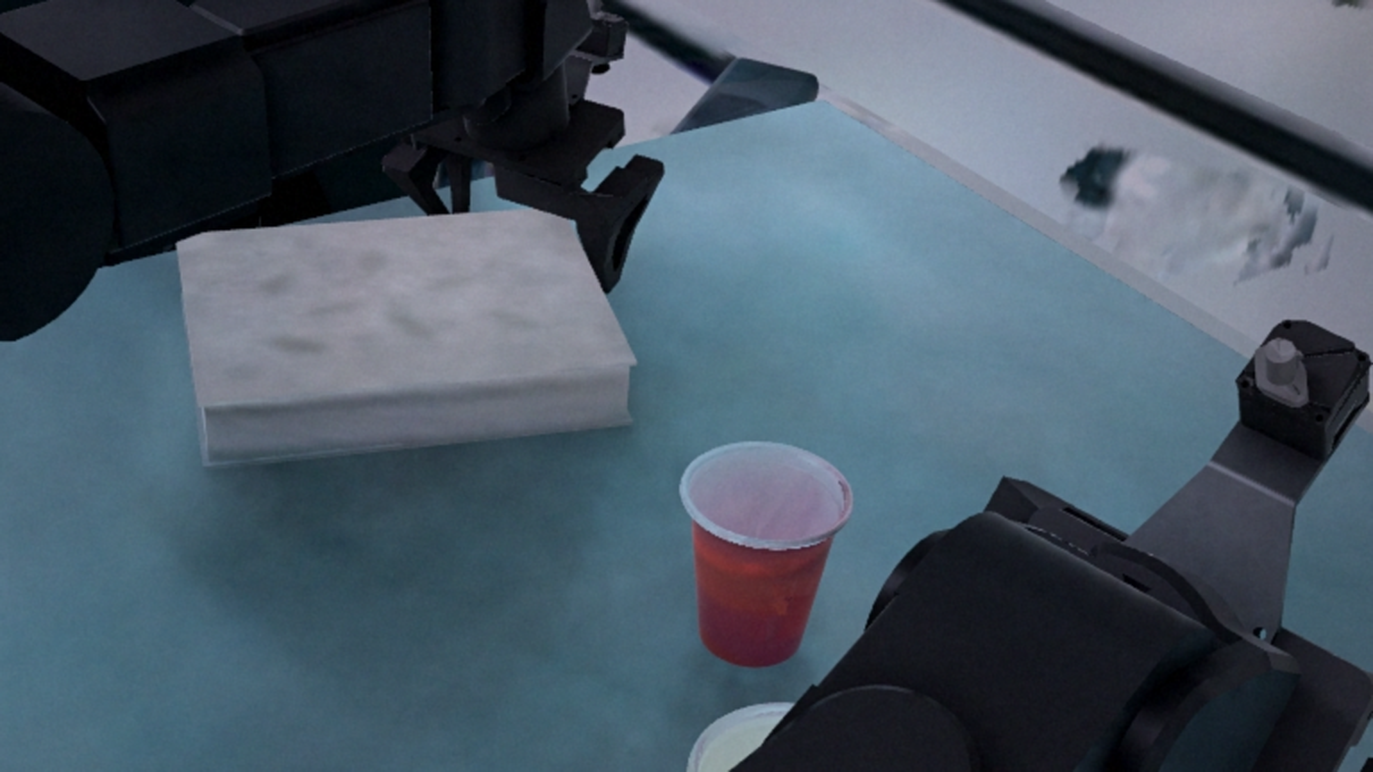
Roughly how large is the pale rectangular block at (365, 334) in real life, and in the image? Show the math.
True span ~ 21.9 cm
Opposite edges: (187, 353), (610, 308)
Span in pixels = sqrt((610 - 187)**2 + (353 - 308)**2) = 425 px
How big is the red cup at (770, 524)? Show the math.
True span ~ 9.6 cm
Opposite edges: (759, 441), (788, 657)
Span in pixels = sqrt((788 - 759)**2 + (657 - 441)**2) = 218 px
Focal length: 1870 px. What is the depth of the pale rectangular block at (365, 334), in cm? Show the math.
Distance = focal length * true span / span in pixels = 1870 * 21.9 / 425 = 96.4 cm
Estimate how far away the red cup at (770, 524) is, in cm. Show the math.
Distance = focal length * true span / span in pixels = 1870 * 9.6 / 218 = 82.3 cm
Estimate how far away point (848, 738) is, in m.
0.38
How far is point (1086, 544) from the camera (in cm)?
51.5
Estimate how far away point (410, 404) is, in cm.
93.6
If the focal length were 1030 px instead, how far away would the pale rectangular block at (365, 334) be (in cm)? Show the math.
Distance = focal length * true span / span in pixels = 1030 * 21.9 / 425 = 53.1 cm
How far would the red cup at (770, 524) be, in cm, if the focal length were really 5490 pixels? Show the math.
Distance = focal length * true span / span in pixels = 5490 * 9.6 / 218 = 241.8 cm
